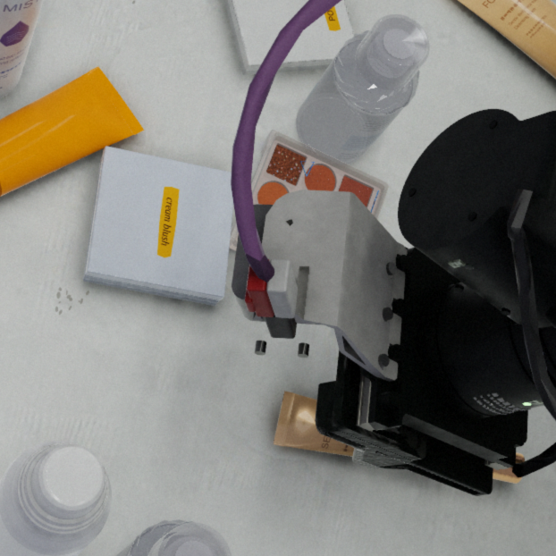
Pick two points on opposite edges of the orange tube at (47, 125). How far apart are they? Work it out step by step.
Real size ≈ 3.8 cm
Edges: (34, 101), (69, 164)
Size in pixels = √((69 − 34)² + (164 − 101)²) = 72 px
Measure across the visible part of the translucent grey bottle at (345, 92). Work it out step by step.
Real size ≈ 4.4 cm
Edges: (321, 76), (389, 124)
Size in pixels = √((389 − 321)² + (124 − 76)²) = 83 px
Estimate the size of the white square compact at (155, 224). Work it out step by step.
Real size ≈ 7.3 cm
Edges: (92, 213), (230, 239)
Size in pixels = √((230 − 92)² + (239 − 213)²) = 140 px
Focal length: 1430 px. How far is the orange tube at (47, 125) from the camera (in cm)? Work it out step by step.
Depth = focal length × real size / size in pixels = 1430 × 3.8 / 72 = 75.5 cm
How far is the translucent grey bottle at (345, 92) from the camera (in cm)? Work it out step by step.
Depth = focal length × real size / size in pixels = 1430 × 4.4 / 83 = 75.8 cm
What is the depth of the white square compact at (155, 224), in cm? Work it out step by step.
Depth = focal length × real size / size in pixels = 1430 × 7.3 / 140 = 74.6 cm
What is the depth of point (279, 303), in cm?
51.8
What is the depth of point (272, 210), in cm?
55.8
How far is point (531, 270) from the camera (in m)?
0.471
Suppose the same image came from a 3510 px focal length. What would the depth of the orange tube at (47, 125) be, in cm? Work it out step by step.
Depth = focal length × real size / size in pixels = 3510 × 3.8 / 72 = 185.2 cm
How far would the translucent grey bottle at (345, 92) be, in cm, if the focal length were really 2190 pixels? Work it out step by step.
Depth = focal length × real size / size in pixels = 2190 × 4.4 / 83 = 116.1 cm
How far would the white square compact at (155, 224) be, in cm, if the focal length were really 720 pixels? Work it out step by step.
Depth = focal length × real size / size in pixels = 720 × 7.3 / 140 = 37.5 cm
